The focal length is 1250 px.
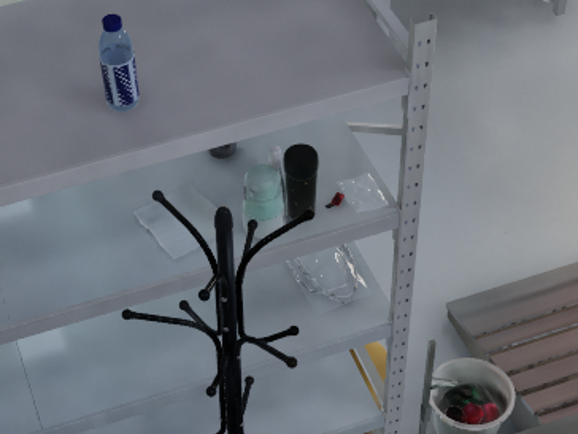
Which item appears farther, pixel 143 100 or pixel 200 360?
pixel 200 360

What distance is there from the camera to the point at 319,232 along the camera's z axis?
9.912 ft

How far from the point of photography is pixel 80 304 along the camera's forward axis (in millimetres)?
2874

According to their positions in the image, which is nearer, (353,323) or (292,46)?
(292,46)

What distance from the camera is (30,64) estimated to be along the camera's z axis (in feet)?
9.20

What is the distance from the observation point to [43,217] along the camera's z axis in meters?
3.07

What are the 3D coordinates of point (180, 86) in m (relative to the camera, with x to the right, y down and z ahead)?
(-0.239, -0.286, 2.744)

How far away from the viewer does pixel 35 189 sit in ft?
8.44

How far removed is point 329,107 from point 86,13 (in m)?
0.65

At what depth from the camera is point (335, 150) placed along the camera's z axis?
322.2 cm

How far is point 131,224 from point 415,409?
172.9 cm

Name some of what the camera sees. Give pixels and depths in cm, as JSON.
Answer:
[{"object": "grey bar", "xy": [426, 418], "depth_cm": 383.2}, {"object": "blue drink bottle", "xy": [113, 61], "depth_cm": 257.8}, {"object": "clear wrapper", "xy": [369, 194], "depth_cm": 309.7}]

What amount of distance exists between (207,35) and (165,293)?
0.61 m

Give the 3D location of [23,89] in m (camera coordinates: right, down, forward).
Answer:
(-0.590, -0.283, 2.745)

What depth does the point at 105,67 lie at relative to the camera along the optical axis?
2.60 m

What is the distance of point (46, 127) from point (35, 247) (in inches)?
17.46

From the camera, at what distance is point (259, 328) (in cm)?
336.7

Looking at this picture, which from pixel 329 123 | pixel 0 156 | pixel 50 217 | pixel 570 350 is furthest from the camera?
pixel 570 350
